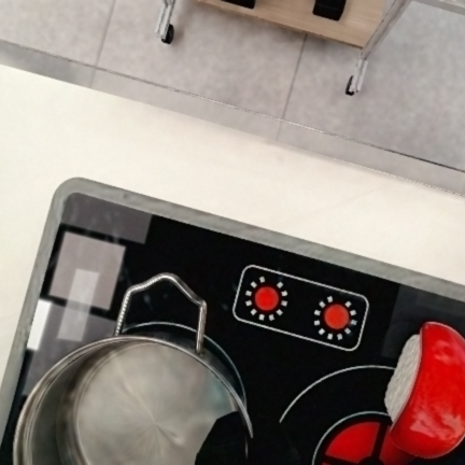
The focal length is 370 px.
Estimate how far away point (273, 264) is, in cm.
19.3
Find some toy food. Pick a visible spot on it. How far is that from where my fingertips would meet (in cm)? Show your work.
Where the fingertips would meet: pixel (248, 436), depth ≈ 16.5 cm
Toy food: pixel (442, 391), depth ≈ 16.2 cm
Ahead = object depth − fingertip depth = 16.2 − 16.5 = -0.3 cm
Right of the fingertips ≈ 8.4 cm
Down from the fingertips ≈ -2.2 cm
Distance = √(ahead² + right² + down²) = √((-0.3)² + 8.4² + (-2.2)²) = 8.7 cm
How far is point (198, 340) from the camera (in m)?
0.15
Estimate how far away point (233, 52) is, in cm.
88.0
